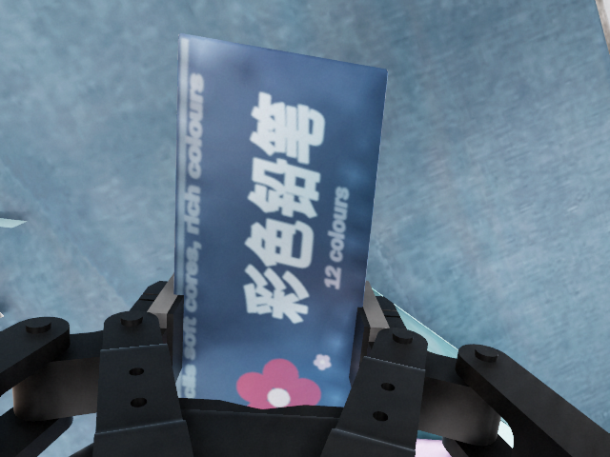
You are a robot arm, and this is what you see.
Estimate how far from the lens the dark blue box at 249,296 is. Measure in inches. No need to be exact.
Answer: Roughly 5 in.
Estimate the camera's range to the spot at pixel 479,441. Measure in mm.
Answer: Roughly 109 mm.
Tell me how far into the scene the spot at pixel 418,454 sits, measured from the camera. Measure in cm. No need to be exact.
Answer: Roughly 24 cm.
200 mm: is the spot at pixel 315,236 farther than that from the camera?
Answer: No.
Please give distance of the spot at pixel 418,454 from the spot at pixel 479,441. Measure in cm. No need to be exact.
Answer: Roughly 14 cm.
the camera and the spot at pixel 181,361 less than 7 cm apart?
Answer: No.
